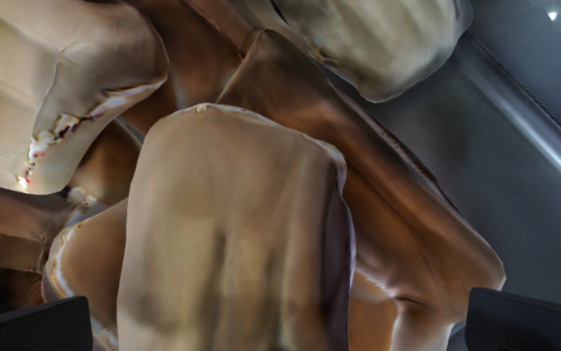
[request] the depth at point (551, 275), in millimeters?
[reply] ~208 millimeters
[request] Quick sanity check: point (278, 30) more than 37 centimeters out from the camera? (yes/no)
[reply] no
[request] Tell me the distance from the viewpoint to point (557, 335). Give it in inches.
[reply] ~2.7 inches
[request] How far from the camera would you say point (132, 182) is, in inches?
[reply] ~4.8 inches
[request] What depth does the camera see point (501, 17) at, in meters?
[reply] ~0.236 meters
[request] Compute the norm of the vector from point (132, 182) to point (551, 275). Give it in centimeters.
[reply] ~19.9 centimeters
